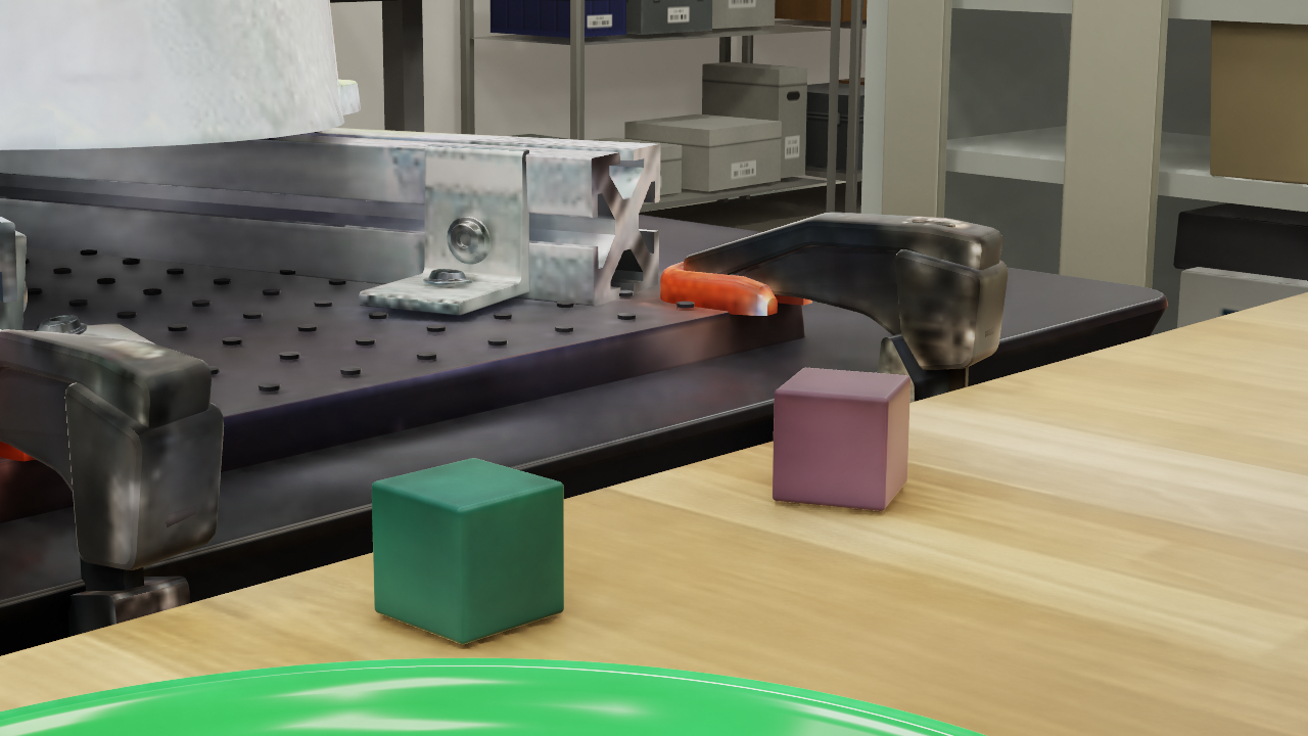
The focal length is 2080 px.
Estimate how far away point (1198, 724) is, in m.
0.335
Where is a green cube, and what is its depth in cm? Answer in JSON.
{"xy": [486, 540], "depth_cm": 36.7}
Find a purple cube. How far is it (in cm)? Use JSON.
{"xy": [854, 437], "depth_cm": 44.8}
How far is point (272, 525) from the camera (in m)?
0.438
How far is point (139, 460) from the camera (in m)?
0.377
